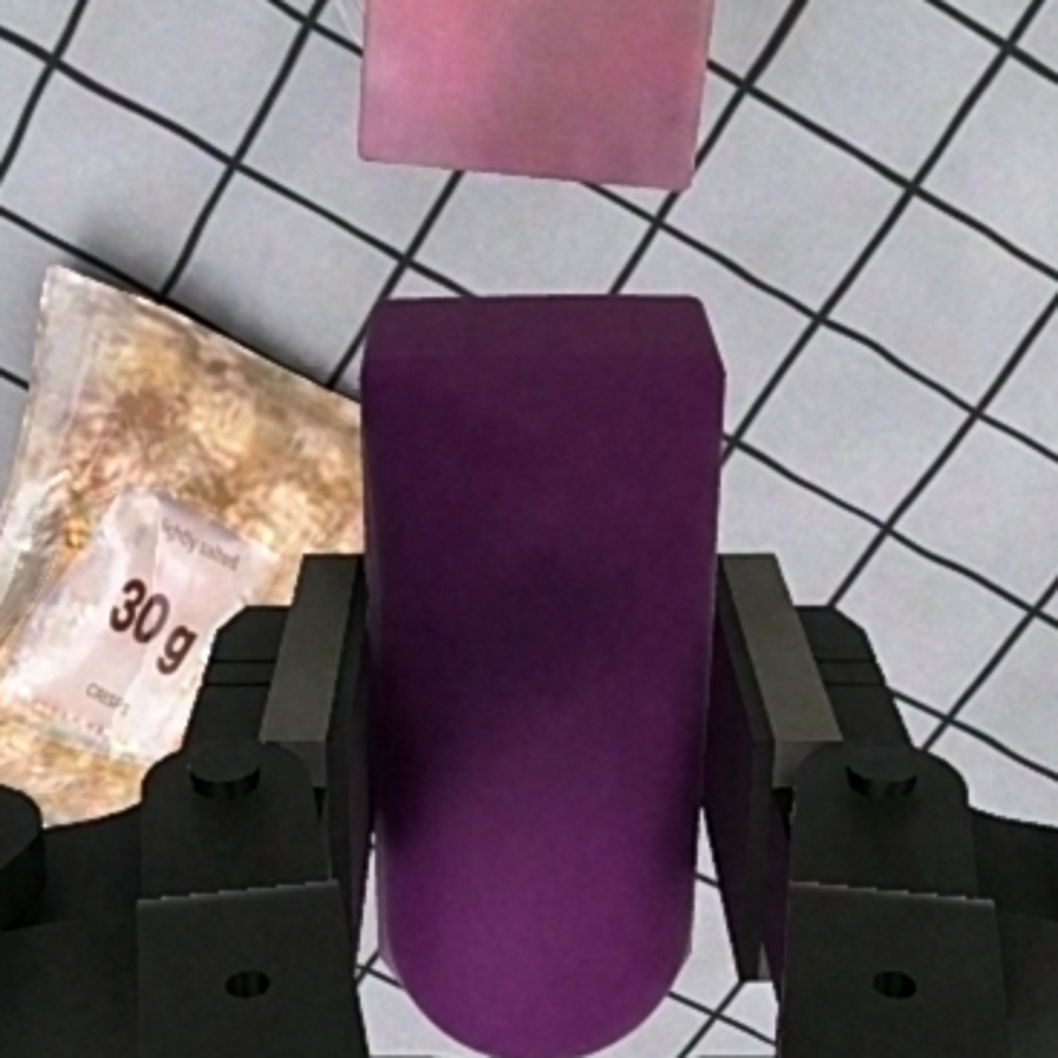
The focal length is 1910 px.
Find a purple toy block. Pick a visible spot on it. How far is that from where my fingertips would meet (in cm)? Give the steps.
Where the fingertips would meet: pixel (539, 675), depth ≈ 17.4 cm
Purple toy block: pixel (485, 572), depth ≈ 14.7 cm
Ahead = object depth − fingertip depth = 14.7 − 17.4 = -2.7 cm
Right of the fingertips ≈ -0.5 cm
Down from the fingertips ≈ -1.0 cm
Straight-line distance = √(ahead² + right² + down²) = √((-2.7)² + (-0.5)² + (-1.0)²) = 2.9 cm
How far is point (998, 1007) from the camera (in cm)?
10.4
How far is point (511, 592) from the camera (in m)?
0.147
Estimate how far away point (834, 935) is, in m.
0.110
